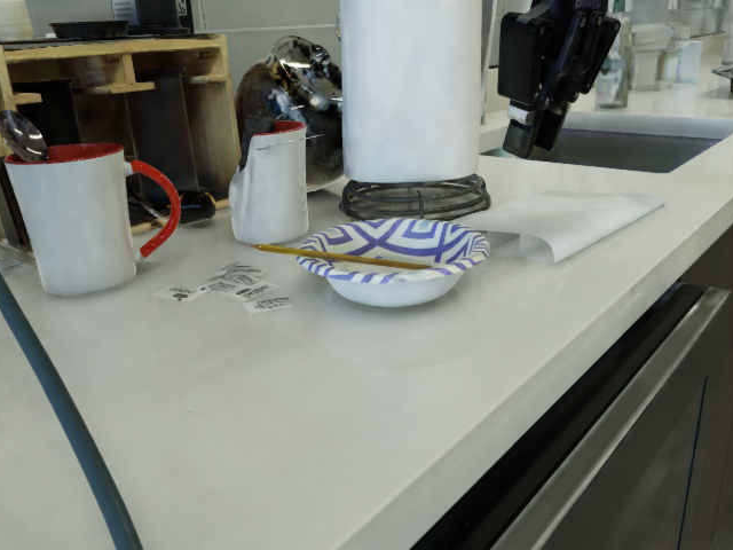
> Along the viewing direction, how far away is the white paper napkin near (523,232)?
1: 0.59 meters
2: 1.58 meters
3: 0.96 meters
1
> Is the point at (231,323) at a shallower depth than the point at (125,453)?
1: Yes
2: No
2
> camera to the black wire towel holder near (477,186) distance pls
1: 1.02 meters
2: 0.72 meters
2
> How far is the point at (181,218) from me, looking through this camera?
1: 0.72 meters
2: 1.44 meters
1
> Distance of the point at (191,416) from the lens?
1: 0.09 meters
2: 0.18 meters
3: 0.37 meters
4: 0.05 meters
3
